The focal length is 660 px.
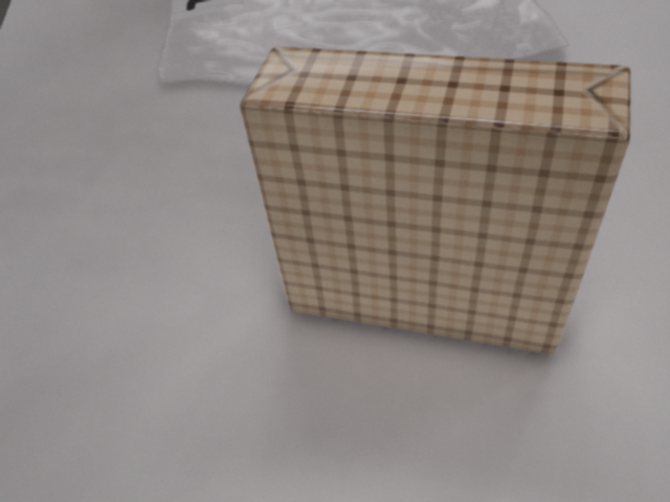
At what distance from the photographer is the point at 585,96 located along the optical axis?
0.167 metres

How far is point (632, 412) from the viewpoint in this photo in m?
0.220

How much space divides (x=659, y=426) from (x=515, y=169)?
10.8cm

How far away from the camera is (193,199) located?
0.996 ft

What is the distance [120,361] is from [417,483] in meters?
0.118

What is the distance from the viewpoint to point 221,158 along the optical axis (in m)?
0.322

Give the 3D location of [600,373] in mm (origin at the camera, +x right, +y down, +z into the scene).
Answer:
(93, 43, 230)

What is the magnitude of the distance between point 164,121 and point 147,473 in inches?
7.56

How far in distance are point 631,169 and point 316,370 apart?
0.564 feet

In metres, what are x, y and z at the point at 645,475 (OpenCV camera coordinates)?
(0.097, 0.070, 0.206)

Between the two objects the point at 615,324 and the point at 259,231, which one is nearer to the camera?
the point at 615,324

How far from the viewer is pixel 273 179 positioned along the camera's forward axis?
19.7 centimetres

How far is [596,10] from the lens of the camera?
38.7cm

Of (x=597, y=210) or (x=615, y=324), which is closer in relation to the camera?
(x=597, y=210)

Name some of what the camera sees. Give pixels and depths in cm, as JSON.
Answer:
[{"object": "beige plaid box", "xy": [512, 226], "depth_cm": 18.8}]

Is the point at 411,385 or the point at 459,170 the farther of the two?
the point at 411,385

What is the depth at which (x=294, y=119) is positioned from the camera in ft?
0.578

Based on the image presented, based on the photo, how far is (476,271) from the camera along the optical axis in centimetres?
20.8
